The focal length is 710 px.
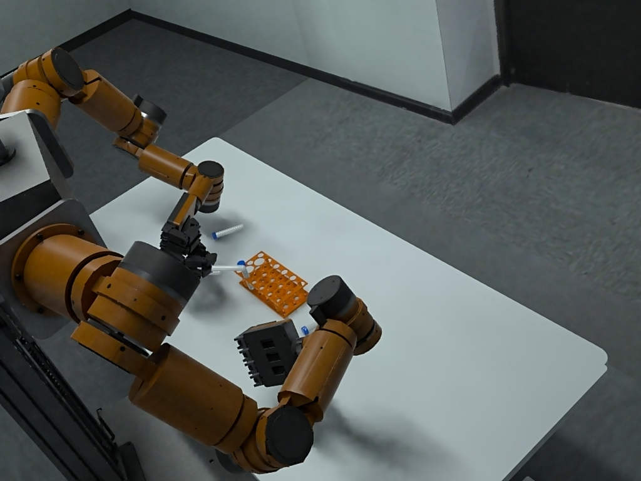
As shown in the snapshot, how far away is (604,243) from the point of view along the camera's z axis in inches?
109.29

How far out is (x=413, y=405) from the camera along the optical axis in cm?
154.4

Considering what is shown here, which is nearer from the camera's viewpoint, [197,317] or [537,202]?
[197,317]

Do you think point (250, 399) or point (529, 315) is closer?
point (250, 399)

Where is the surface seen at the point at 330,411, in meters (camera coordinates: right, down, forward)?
(0.022, 0.381, 1.583)

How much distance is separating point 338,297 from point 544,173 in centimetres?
218.2

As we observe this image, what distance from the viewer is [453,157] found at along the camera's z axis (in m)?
3.414

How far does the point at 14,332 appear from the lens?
152.5cm

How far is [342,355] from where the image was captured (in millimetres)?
1224

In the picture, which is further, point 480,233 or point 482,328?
point 480,233

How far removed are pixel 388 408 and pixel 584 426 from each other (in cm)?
97.7

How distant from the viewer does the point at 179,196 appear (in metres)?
2.362

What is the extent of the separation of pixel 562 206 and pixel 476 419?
1729 mm

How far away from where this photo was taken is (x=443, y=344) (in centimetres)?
164.9

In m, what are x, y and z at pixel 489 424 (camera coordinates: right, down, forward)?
(0.349, 0.380, 1.466)

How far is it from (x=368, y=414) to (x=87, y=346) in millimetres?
722

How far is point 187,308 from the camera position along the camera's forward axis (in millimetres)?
1946
